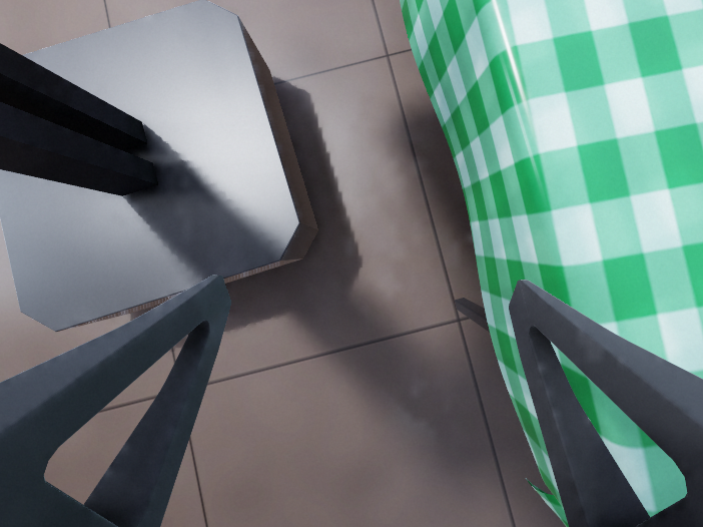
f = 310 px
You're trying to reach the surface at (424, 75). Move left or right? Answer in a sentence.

With the gripper as reference, the surface at (424, 75) sits to the right.

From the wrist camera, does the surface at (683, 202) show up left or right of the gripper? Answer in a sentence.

To line up with the surface at (683, 202), the gripper must shift right.

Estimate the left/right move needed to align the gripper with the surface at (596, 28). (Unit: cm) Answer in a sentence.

The off-center distance of the surface at (596, 28) from the gripper centerline is 15 centimetres to the right.

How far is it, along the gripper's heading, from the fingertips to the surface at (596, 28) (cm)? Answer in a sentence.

The approach-axis offset between the TCP and the surface at (596, 28) is 18 centimetres.

